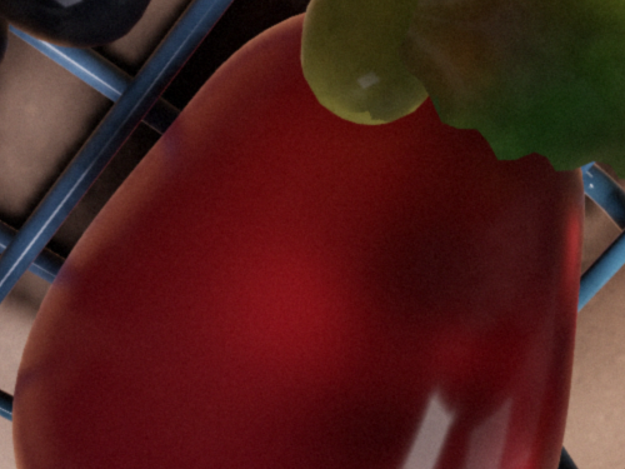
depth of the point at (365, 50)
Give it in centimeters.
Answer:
13.6 centimeters
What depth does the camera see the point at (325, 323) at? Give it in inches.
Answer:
5.6 inches
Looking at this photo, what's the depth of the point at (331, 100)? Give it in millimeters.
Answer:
141 millimeters
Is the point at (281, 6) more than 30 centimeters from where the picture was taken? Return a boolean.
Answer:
False
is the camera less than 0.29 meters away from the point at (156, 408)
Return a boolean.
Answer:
True
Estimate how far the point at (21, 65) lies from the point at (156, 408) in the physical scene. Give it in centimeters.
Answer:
6.2 centimeters
